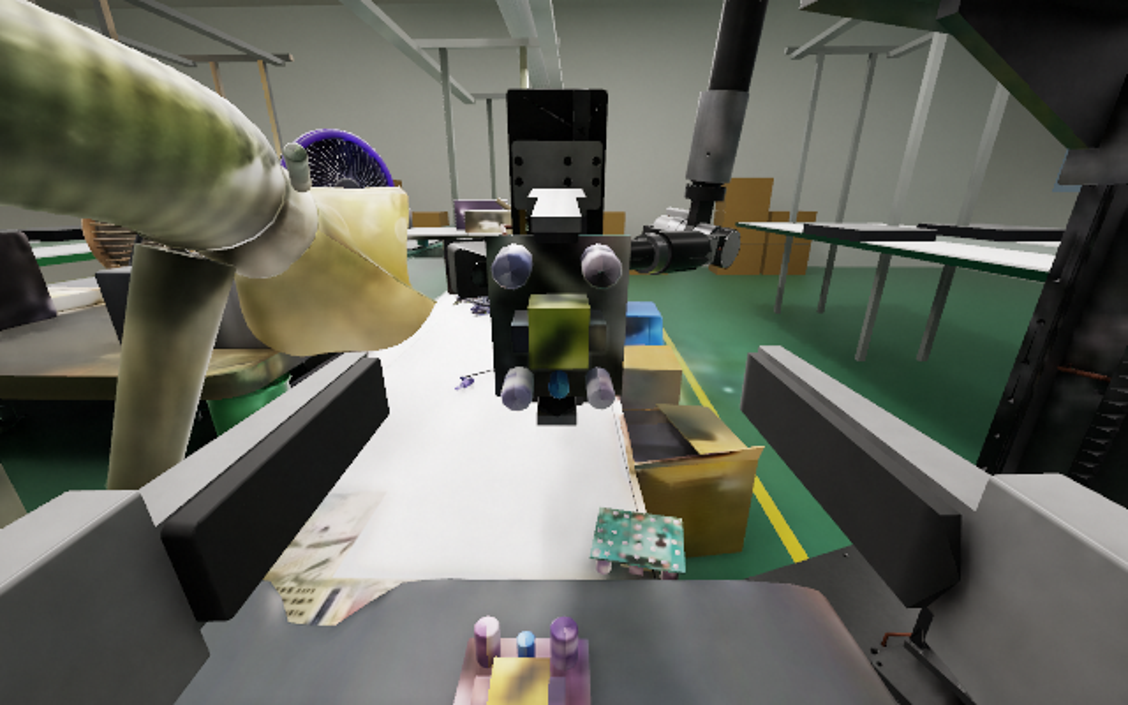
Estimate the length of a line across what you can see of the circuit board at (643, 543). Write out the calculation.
True span ≈ 5.3 cm
Opposite edges: (592, 539), (683, 547)
Span in the image = √((683 − 592)² + (547 − 539)²) = 91 px
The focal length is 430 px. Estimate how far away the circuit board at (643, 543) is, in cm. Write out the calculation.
Distance = focal length × true span ÷ span in the image = 430 × 5.3 ÷ 91 = 25.0 cm
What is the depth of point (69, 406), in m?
0.474
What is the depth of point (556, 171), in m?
0.182
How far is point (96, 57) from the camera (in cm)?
15.0
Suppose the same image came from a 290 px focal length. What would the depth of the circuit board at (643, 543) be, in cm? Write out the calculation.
Distance = focal length × true span ÷ span in the image = 290 × 5.3 ÷ 91 = 16.9 cm
